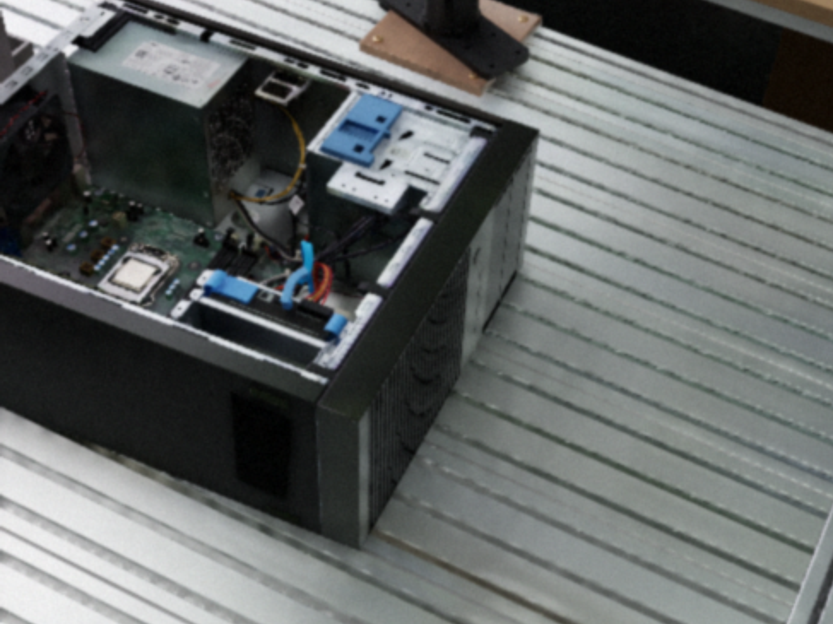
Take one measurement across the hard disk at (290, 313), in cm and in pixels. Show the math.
True span ~ 11.5 cm
Endpoints: (207, 282), (341, 332)
Span in pixels = sqrt((341 - 207)**2 + (332 - 282)**2) = 143 px
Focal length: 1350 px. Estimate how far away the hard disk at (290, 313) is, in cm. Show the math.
Distance = focal length * true span / span in pixels = 1350 * 11.5 / 143 = 108.6 cm
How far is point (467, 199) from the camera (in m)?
1.126
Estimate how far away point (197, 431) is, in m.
1.056
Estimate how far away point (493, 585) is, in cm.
109.5
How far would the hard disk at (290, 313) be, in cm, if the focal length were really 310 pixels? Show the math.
Distance = focal length * true span / span in pixels = 310 * 11.5 / 143 = 24.9 cm
